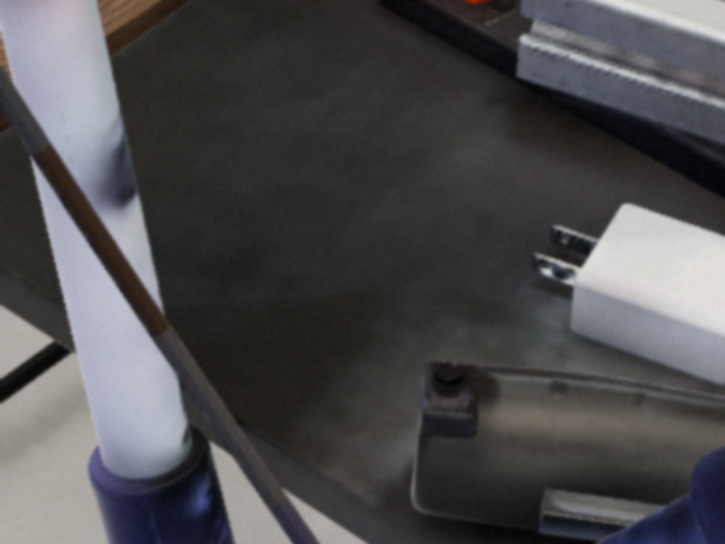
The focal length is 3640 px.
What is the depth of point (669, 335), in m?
0.981
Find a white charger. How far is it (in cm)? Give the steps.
Position in the image: (656, 281)
Edges: (627, 353), (673, 218)
Apparent span = sqrt((673 - 627)^2 + (353 - 218)^2) = 143 px
Real span: about 4.0 cm
Distance = focal length * real span / apparent span = 3640 * 4.0 / 143 = 101.8 cm
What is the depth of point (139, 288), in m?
0.617
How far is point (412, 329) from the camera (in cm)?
99.4
